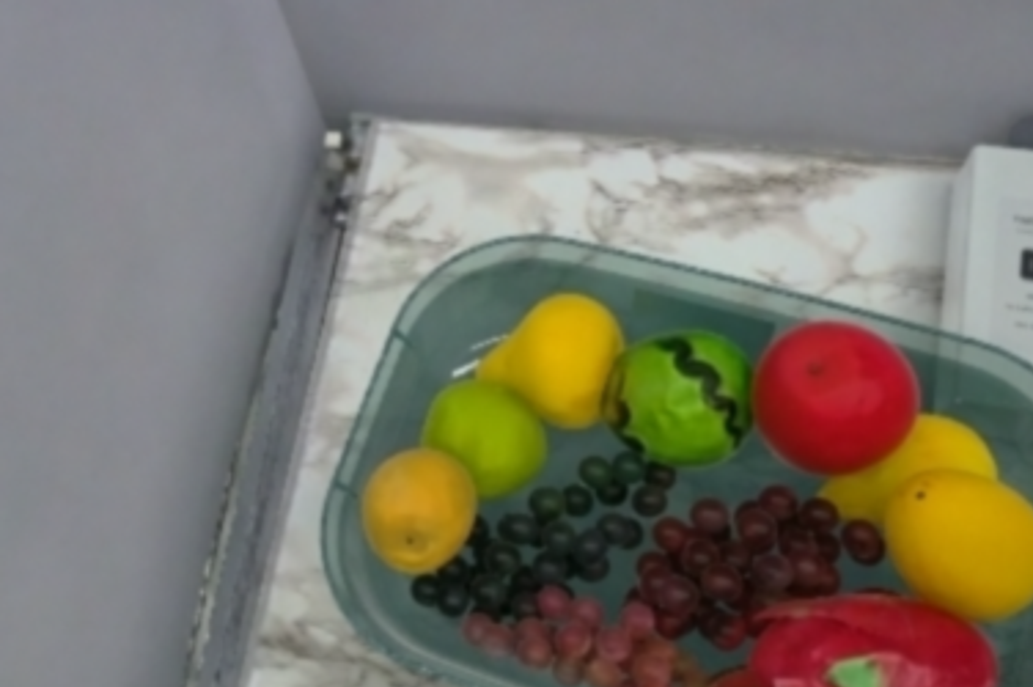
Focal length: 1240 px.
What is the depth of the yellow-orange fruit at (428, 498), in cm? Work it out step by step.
Actual size ≈ 6.3 cm
Edge pixels: (376, 551), (461, 467)
Size in the image = sqrt((461 - 376)^2 + (551 - 467)^2) = 120 px
Depth = focal length * actual size / size in the image = 1240 * 6.3 / 120 = 65.1 cm
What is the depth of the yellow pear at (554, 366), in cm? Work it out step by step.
Actual size ≈ 6.7 cm
Edge pixels: (530, 406), (594, 302)
Size in the image = sqrt((594 - 530)^2 + (406 - 302)^2) = 122 px
Depth = focal length * actual size / size in the image = 1240 * 6.7 / 122 = 68.1 cm
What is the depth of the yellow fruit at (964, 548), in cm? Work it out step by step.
Actual size ≈ 6.5 cm
Edge pixels: (939, 605), (994, 480)
Size in the image = sqrt((994 - 939)^2 + (605 - 480)^2) = 137 px
Depth = focal length * actual size / size in the image = 1240 * 6.5 / 137 = 58.8 cm
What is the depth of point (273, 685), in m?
0.714
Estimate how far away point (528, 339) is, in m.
0.682
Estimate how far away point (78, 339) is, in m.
0.574
